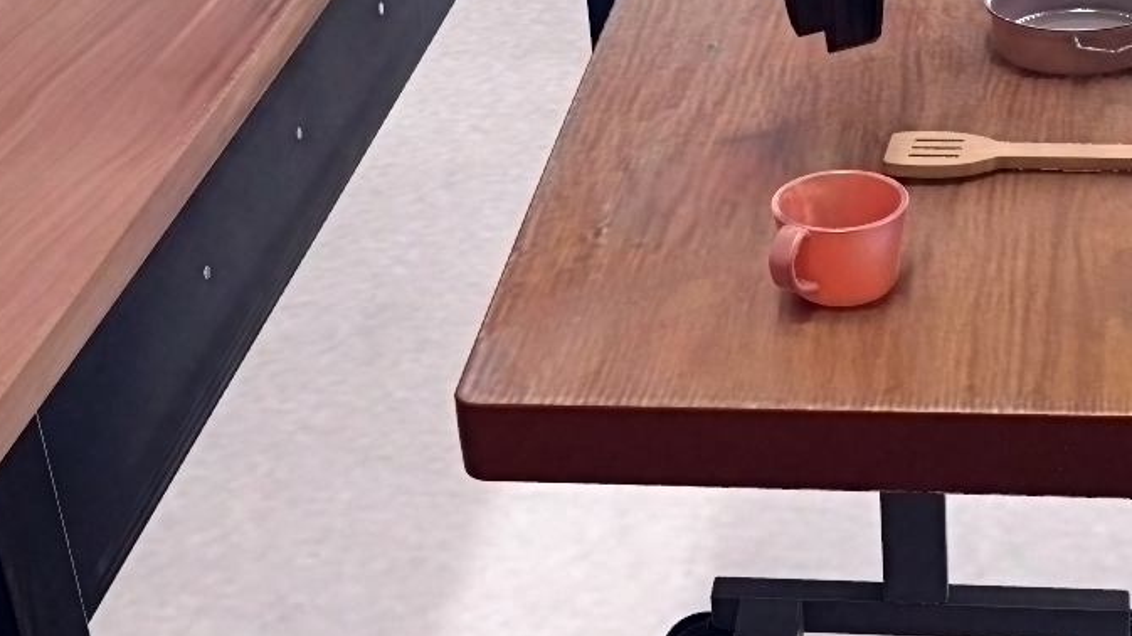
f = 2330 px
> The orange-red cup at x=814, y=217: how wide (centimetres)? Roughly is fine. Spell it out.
Six centimetres.
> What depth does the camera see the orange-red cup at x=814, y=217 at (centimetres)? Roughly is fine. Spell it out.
One hundred four centimetres.
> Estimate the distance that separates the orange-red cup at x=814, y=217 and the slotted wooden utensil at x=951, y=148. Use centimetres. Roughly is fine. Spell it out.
Twelve centimetres.
